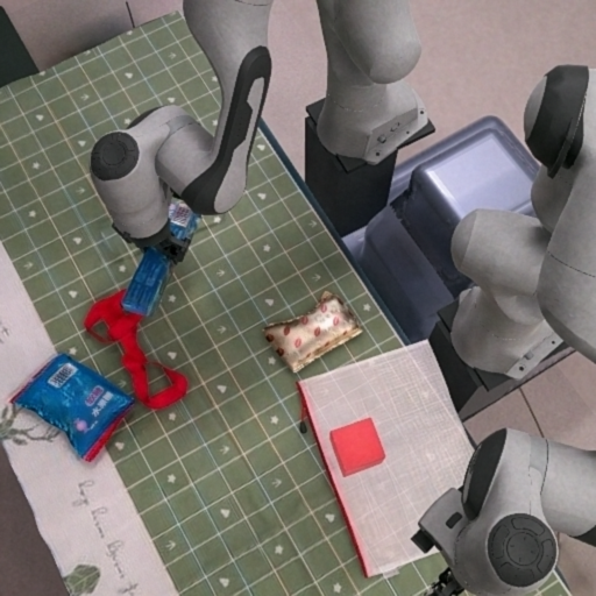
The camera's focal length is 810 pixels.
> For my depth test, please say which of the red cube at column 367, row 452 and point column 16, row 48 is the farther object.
point column 16, row 48
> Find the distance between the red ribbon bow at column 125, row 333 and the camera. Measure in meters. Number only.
1.45
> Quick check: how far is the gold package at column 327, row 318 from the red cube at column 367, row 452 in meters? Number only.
0.26
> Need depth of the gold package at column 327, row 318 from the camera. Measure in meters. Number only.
1.45
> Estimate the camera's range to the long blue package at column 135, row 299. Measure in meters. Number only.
1.36
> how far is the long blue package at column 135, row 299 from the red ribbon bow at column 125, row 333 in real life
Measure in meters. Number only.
0.11
